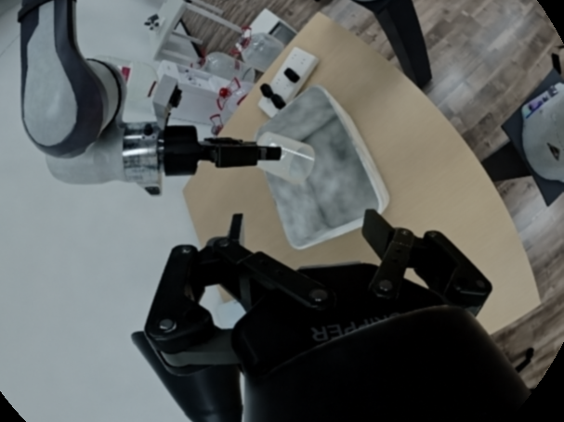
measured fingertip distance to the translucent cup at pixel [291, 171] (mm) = 199
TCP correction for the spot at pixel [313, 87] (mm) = 80 to the right / 138 up
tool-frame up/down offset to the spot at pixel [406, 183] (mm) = 53 down
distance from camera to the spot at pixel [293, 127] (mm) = 566
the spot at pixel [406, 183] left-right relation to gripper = right
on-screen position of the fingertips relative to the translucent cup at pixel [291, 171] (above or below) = below
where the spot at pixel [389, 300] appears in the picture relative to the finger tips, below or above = below
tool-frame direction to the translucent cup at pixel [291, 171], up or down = down
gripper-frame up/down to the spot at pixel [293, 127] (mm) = 46 up
